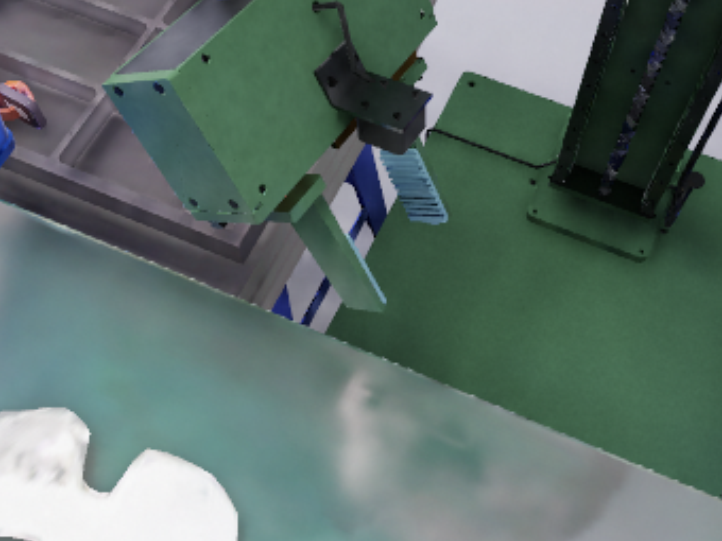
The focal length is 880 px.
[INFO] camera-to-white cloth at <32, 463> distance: 53.1 cm
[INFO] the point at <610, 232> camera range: 115.1 cm
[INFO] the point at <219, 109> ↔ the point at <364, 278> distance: 12.1 cm
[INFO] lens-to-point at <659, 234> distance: 116.5 cm
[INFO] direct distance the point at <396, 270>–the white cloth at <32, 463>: 67.1 cm
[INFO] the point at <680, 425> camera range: 104.2 cm
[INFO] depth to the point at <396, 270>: 114.8 cm
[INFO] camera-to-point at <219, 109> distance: 34.1 cm
